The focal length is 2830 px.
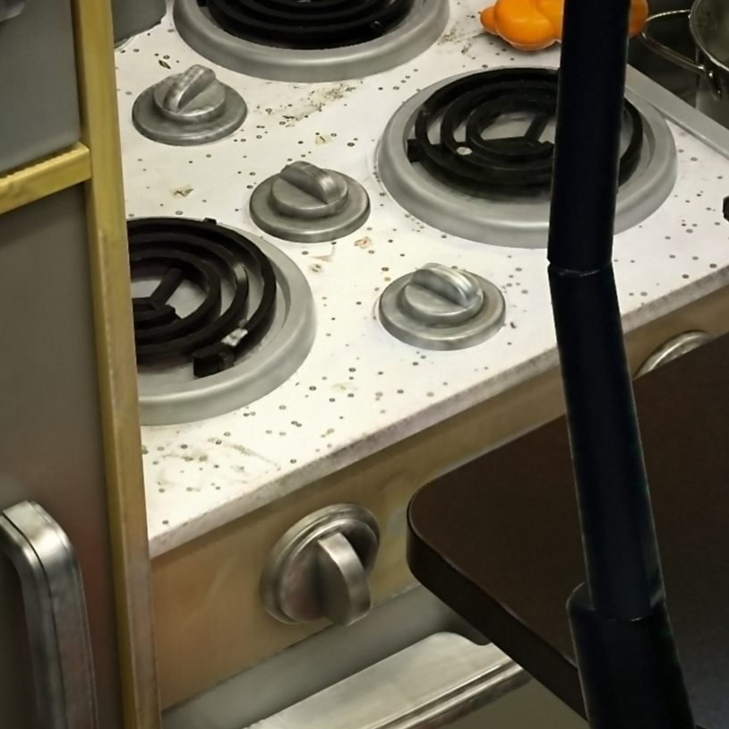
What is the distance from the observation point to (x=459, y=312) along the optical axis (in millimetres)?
1176

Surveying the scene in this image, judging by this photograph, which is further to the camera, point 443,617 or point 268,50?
point 268,50

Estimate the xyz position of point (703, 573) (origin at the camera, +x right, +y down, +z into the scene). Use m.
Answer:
(0.103, 0.064, 0.860)

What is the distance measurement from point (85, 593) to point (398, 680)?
178 mm

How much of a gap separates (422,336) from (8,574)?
0.22 m

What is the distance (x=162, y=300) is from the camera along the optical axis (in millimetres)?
1184

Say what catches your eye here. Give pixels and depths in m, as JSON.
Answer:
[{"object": "hob knob", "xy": [461, 291], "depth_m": 1.175}, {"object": "oven knob", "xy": [336, 561], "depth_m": 1.125}]

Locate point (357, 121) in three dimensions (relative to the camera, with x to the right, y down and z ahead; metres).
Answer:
(-0.003, -0.113, 1.312)

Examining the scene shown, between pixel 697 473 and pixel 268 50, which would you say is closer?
pixel 697 473

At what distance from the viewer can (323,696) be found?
47.26 inches

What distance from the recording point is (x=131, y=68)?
1349mm

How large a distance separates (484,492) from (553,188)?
303mm

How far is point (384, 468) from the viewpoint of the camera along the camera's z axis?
115.5 cm

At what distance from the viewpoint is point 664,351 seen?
1.22 meters

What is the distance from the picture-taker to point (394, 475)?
3.810ft

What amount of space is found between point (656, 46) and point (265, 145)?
0.701ft

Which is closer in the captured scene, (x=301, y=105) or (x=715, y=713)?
(x=715, y=713)

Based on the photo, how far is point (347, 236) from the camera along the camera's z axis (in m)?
1.24
